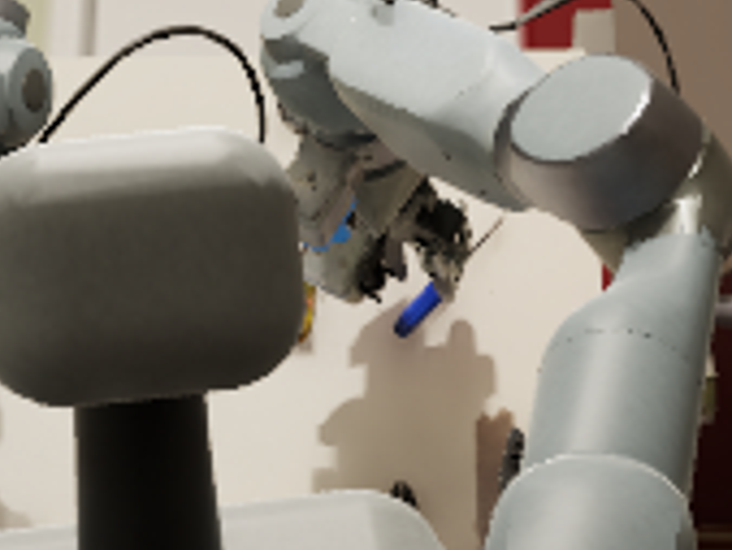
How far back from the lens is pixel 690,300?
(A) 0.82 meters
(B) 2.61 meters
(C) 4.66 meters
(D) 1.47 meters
(B) 2.61 meters

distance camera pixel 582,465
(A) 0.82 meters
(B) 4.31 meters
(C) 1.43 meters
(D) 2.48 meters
(D) 2.48 meters

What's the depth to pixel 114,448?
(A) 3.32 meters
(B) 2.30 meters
(B) 2.30 meters

